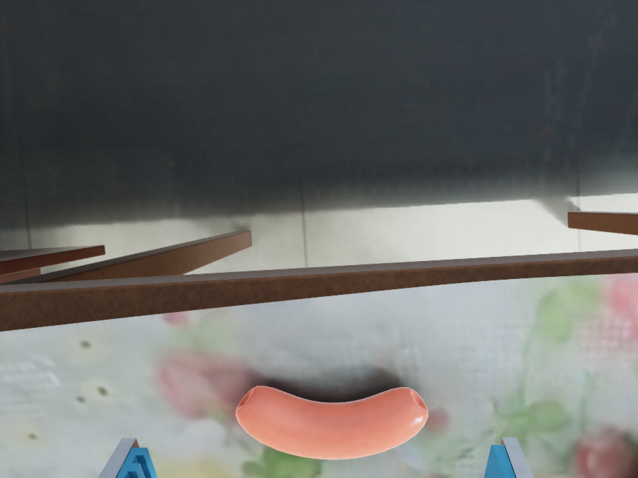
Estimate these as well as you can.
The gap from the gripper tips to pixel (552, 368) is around 10.2 centimetres.
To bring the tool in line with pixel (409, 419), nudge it right.
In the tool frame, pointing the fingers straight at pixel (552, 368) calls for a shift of 8.6 centimetres right and 1.9 centimetres down.
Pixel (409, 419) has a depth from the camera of 14.5 centimetres.
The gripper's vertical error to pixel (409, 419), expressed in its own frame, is 2.2 centimetres down.
